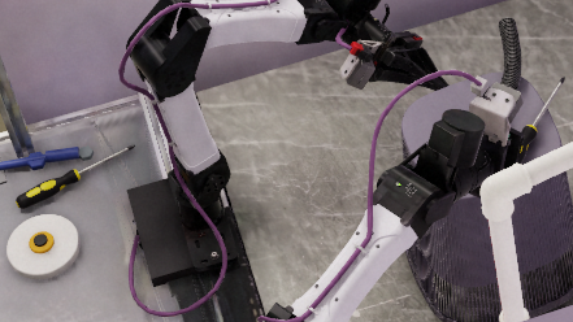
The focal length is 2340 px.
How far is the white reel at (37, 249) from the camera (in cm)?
360.5
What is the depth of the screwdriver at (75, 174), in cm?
370.5
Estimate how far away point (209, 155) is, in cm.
348.5
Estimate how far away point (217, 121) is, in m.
3.76
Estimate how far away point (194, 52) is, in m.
3.29
